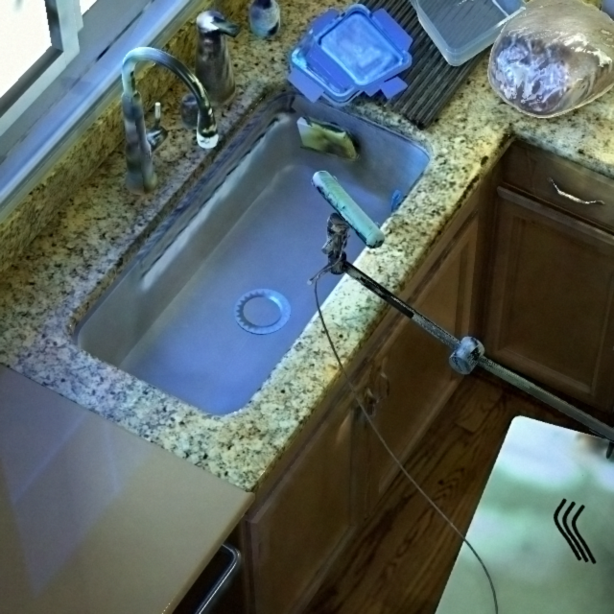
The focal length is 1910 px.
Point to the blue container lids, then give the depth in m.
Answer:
(362, 44), 3.804 m

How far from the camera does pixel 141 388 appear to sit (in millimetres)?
3350

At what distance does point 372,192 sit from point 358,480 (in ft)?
1.934

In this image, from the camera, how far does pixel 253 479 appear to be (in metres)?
3.232

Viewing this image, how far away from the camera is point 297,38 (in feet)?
12.710

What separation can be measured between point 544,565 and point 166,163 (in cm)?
106.6

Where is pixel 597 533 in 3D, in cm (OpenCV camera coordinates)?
(50.3, 39.4, 330.8)

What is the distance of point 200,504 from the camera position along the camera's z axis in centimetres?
320.4

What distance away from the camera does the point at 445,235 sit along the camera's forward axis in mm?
3730

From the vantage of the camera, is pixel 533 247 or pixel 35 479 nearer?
pixel 35 479

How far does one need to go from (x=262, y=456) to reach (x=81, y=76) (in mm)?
794

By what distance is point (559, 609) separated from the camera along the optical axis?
3.218 m

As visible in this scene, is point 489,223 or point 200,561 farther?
point 489,223

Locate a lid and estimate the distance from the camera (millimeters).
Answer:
(301, 83), 3771 millimeters

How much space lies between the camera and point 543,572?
10.706 feet

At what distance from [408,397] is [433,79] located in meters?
0.682

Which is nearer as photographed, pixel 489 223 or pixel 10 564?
pixel 10 564

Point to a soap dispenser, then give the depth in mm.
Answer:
(212, 23), 3620 mm

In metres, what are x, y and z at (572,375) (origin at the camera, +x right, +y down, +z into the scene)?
(0.589, 0.152, 4.235)

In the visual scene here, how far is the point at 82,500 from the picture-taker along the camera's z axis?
126.40 inches
